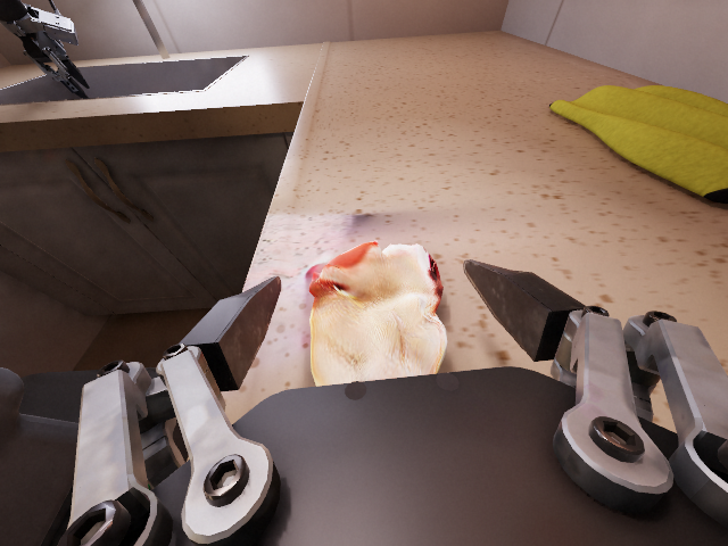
> how far away is the yellow cloth at pixel <640, 124> from the camera in this shot
(Unit: cm) Answer in JSON.
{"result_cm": 25.7}
> Tell me the distance between the camera and point <126, 19>. (Unit: cm) Answer in JSON.
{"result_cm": 77.6}
> When you look at this photo, can you tell me which of the two, point <32, 22> or point <198, 36>, is positioned farther away from the camera that took it? Answer in JSON.
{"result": "point <198, 36>"}
> Which one is more in the foreground, point <292, 17> or point <17, 502>? Answer in JSON.
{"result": "point <17, 502>"}
> Relative to the camera, is point <224, 196> farther off than point <661, 256>? Answer in JSON.
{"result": true}
